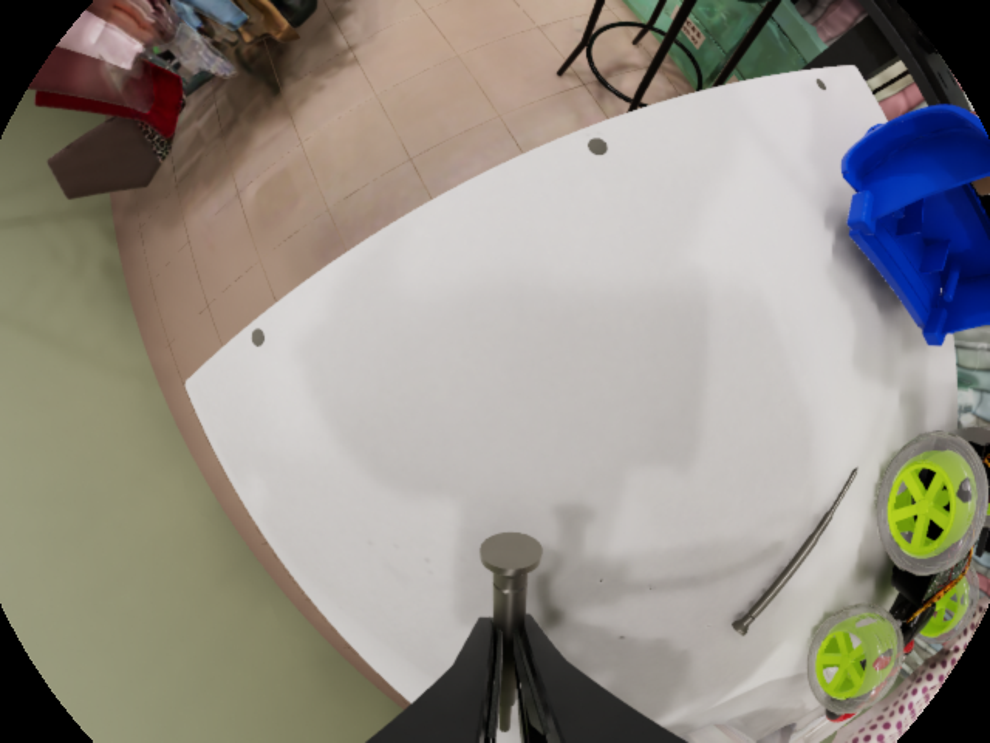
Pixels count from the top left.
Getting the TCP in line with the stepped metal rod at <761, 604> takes 125 mm to the right and 34 mm down.
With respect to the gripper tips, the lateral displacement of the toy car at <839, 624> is 190 mm to the right.
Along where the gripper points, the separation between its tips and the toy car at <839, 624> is 11 mm.
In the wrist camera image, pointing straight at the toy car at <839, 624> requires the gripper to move down.
